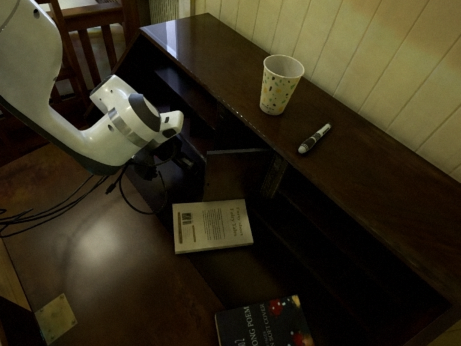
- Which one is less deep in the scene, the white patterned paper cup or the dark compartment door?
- the white patterned paper cup
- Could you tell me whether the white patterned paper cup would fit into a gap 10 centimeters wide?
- yes
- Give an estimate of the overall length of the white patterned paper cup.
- 12.9 centimeters
